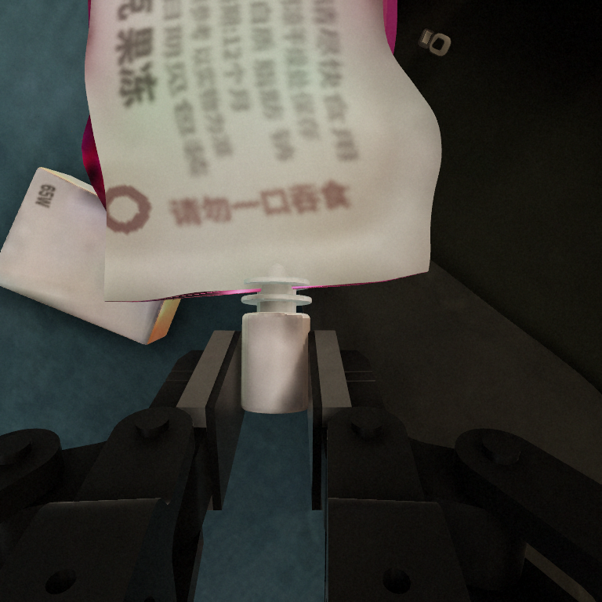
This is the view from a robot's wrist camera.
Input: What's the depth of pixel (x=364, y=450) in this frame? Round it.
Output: About 6 cm.
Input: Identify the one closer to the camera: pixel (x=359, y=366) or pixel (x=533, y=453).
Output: Pixel (x=533, y=453).
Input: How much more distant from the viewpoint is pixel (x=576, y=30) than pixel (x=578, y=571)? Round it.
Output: About 17 cm.
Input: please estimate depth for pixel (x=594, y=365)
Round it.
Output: About 23 cm.
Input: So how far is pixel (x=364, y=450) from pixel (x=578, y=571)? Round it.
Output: About 3 cm.
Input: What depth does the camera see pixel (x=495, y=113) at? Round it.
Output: About 22 cm.
